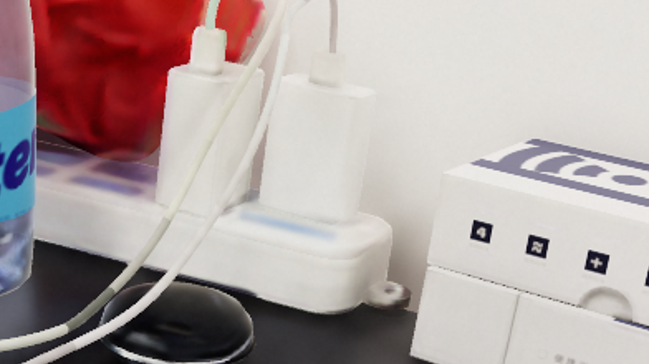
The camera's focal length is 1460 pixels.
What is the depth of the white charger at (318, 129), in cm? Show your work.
Real size: about 6.7 cm
Opposite edges: (305, 216), (330, 53)
Size in the image = sqrt((330 - 305)^2 + (216 - 53)^2) = 165 px
Distance from the camera = focal length * real size / size in the image = 1460 * 6.7 / 165 = 59.3 cm
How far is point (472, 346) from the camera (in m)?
0.541
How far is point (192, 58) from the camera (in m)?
0.592
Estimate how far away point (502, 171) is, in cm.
54.1
